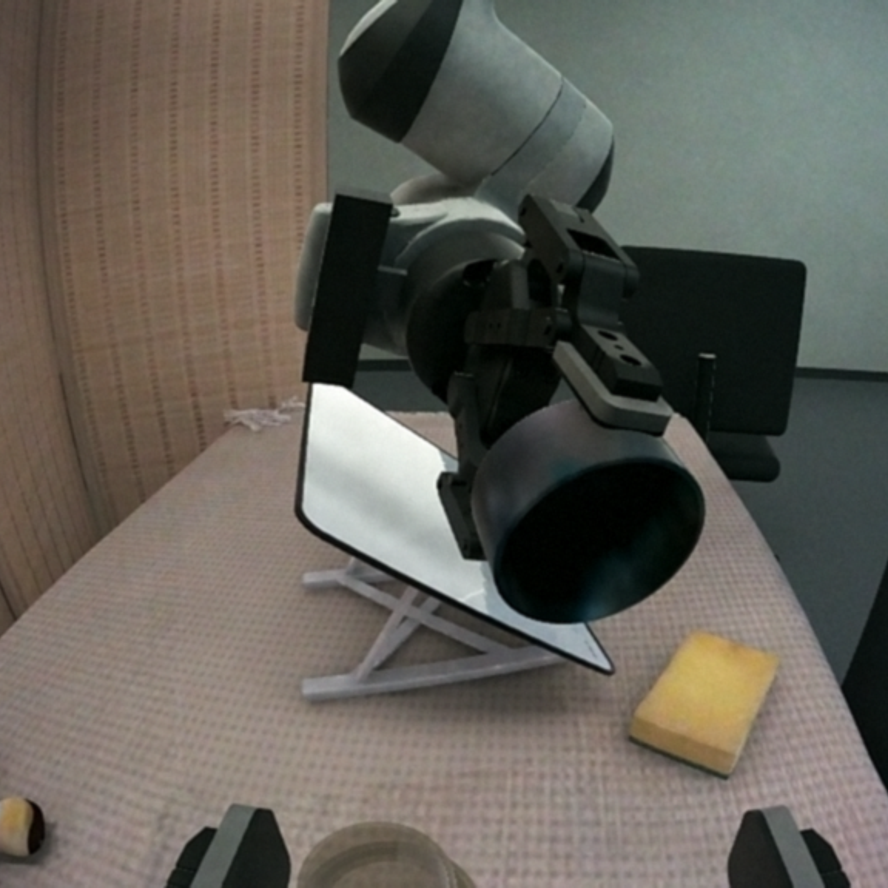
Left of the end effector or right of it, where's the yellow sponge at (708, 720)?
right
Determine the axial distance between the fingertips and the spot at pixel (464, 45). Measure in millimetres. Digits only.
240
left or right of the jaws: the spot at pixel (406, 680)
left
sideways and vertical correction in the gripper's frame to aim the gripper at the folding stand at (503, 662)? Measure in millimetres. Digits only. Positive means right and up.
-7, -161
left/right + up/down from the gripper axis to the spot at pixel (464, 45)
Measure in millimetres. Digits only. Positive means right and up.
-25, 227
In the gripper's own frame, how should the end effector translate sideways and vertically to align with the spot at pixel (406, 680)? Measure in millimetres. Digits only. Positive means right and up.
-74, -164
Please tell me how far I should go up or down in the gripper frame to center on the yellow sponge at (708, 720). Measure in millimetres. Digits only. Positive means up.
-153
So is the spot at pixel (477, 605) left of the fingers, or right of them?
left
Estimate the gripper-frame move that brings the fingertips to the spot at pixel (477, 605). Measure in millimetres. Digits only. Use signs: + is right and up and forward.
-19, -71, 210
